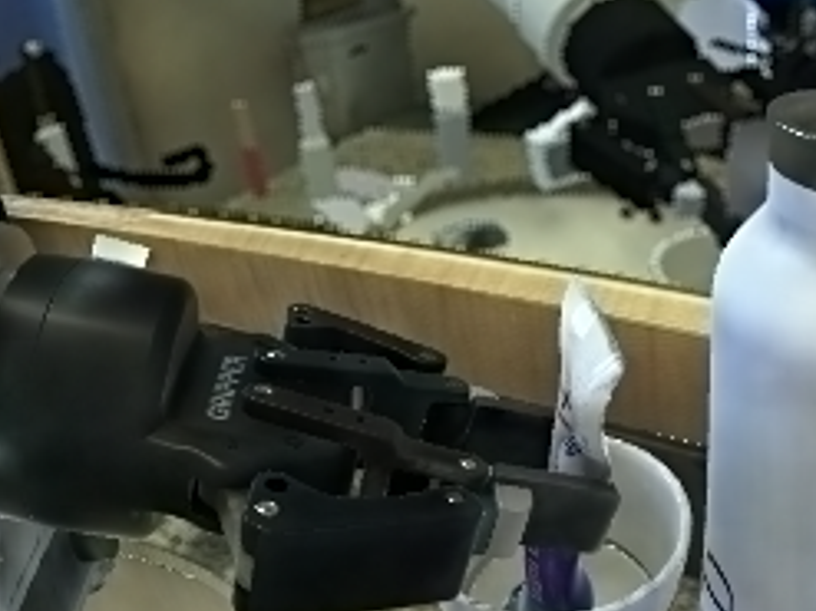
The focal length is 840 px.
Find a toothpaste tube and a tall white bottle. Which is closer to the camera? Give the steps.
Toothpaste tube: at (583, 368), depth ≈ 21.9 cm
Tall white bottle: at (814, 477), depth ≈ 17.0 cm
Depths: 17.0 < 21.9
Closer to the camera: tall white bottle
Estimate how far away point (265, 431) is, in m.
0.21
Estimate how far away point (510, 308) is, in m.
0.35
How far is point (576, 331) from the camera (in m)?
0.23
